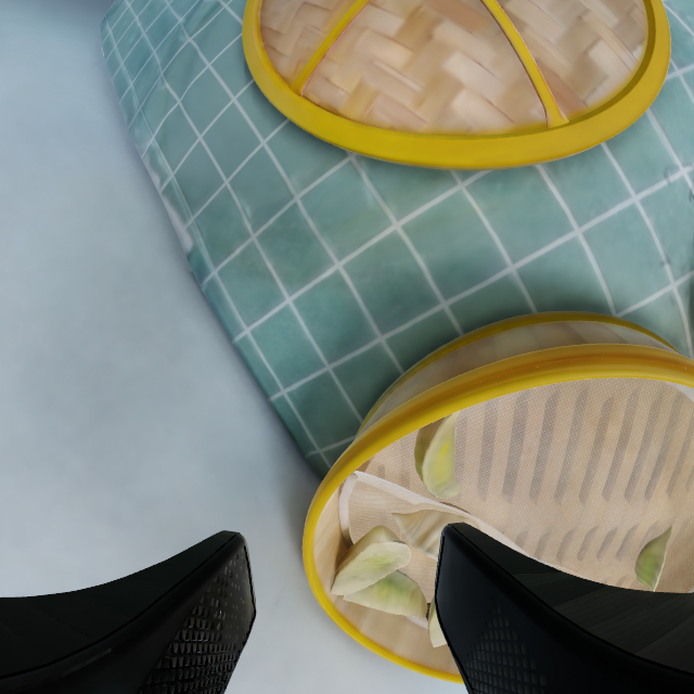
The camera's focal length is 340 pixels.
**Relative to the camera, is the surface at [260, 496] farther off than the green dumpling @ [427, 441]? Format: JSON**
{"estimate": true}

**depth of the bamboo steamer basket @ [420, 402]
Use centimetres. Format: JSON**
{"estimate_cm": 11.0}

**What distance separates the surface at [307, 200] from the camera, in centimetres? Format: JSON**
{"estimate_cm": 17.6}

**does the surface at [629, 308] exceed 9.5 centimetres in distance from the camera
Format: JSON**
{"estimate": true}

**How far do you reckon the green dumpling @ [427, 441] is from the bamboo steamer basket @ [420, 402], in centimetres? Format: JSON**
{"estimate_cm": 4.1}

